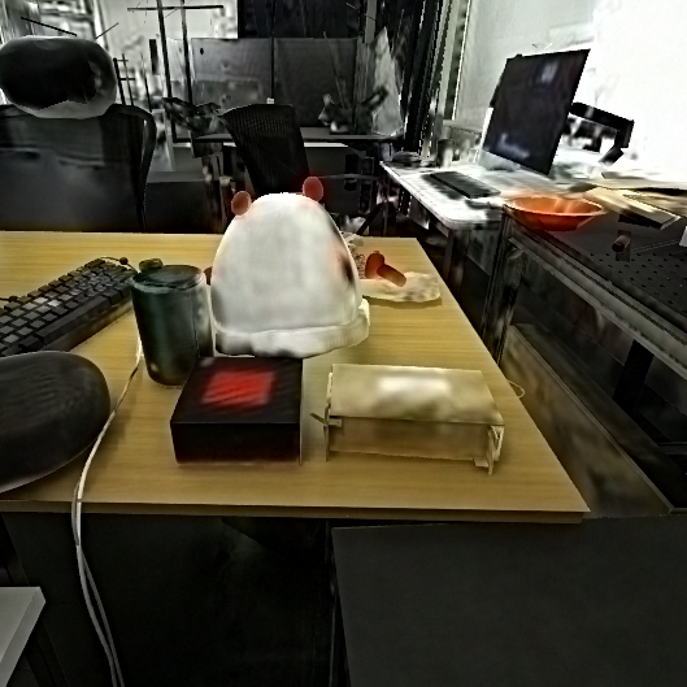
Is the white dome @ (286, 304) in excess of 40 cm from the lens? yes
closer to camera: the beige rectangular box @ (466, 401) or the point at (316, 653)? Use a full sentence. Looking at the beige rectangular box @ (466, 401) and the point at (316, 653), the camera sits closer to the beige rectangular box @ (466, 401).
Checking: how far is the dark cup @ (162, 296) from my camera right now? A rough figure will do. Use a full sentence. The dark cup @ (162, 296) lies at roughly 47 cm from the camera.
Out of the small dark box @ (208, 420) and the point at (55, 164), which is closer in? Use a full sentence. Between the small dark box @ (208, 420) and the point at (55, 164), the one closer to the camera is the small dark box @ (208, 420).
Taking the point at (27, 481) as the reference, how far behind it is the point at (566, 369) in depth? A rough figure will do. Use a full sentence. The range offset of the point at (566, 369) beyond the point at (27, 481) is 41 cm.
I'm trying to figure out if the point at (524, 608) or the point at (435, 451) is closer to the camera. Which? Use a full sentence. In the comparison between the point at (524, 608) and the point at (435, 451), the closer to the camera is the point at (524, 608).
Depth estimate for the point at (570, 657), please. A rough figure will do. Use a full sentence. In this image, the depth of the point at (570, 657) is roughly 35 cm.
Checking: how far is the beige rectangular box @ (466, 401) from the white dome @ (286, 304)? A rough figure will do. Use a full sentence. A straight line from the beige rectangular box @ (466, 401) to the white dome @ (286, 304) would be 21 cm long.
